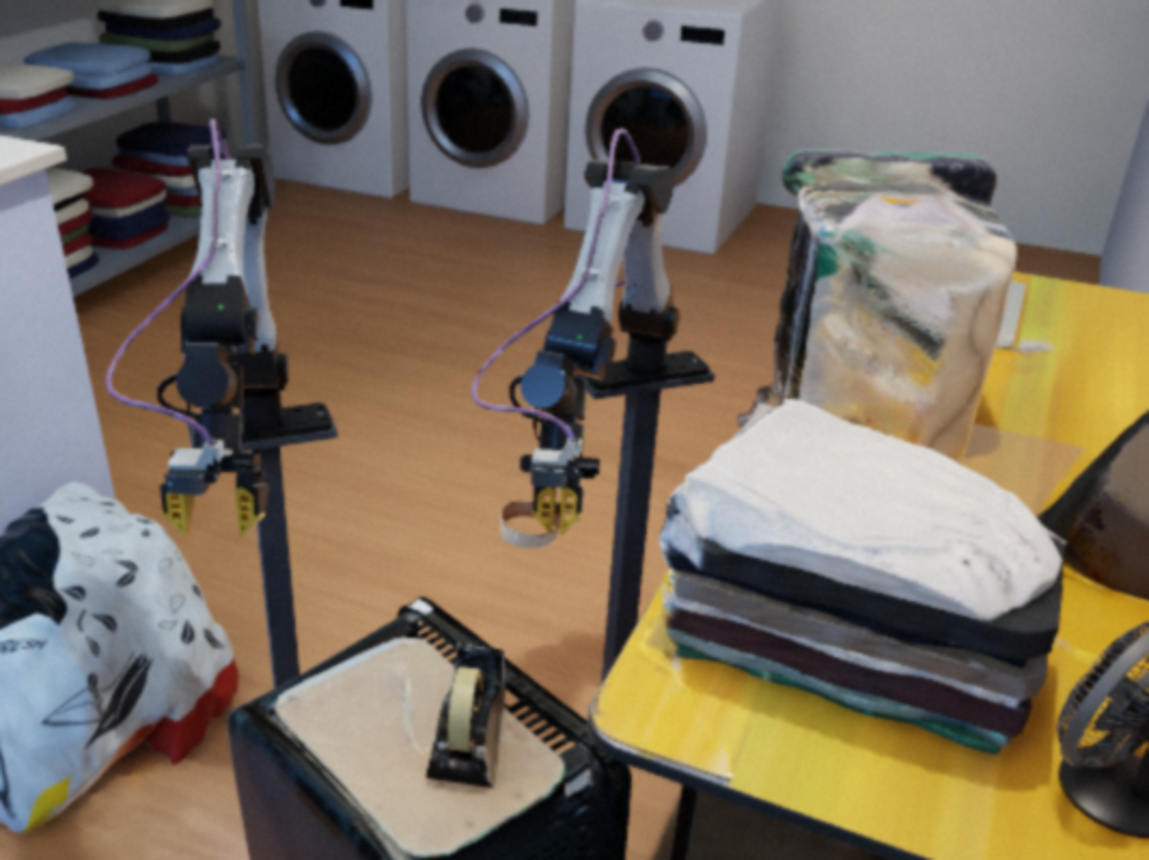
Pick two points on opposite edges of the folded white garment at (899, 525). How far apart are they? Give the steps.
Real size ≈ 35.3 cm
Endpoints: (711, 455), (1053, 583)
Size in pixels = √((1053 − 711)² + (583 − 455)²) = 365 px
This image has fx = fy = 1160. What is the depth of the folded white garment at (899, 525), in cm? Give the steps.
Distance from the camera = focal length × real size ÷ size in pixels = 1160 × 35.3 ÷ 365 = 112.2 cm
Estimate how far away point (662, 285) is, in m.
1.734
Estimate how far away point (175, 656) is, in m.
2.079
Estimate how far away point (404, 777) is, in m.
1.317
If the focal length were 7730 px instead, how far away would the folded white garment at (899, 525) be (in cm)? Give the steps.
Distance from the camera = focal length × real size ÷ size in pixels = 7730 × 35.3 ÷ 365 = 747.6 cm
